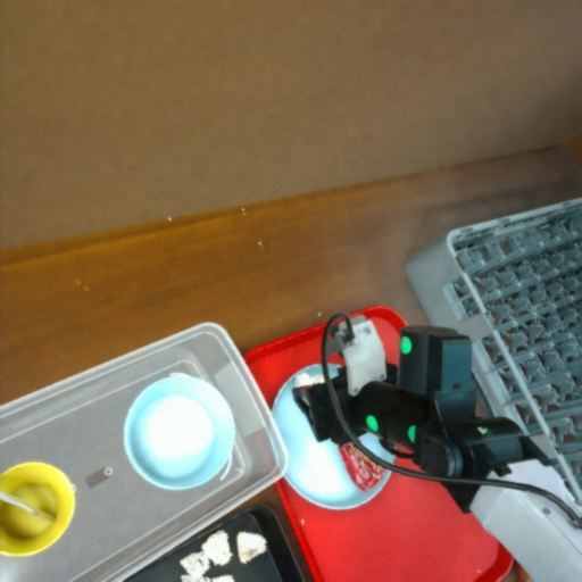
viewer distance to the light blue bowl at x=194, y=424 ... 61.3 centimetres
viewer distance to the point at x=155, y=398 ... 60.0 centimetres
viewer distance to the gray dishwasher rack at x=429, y=279 ... 83.4 centimetres
viewer distance to the point at x=257, y=509 ... 60.0 centimetres
viewer distance to the point at x=421, y=99 ... 71.9 centimetres
viewer distance to the white spoon at x=34, y=510 ... 48.7 centimetres
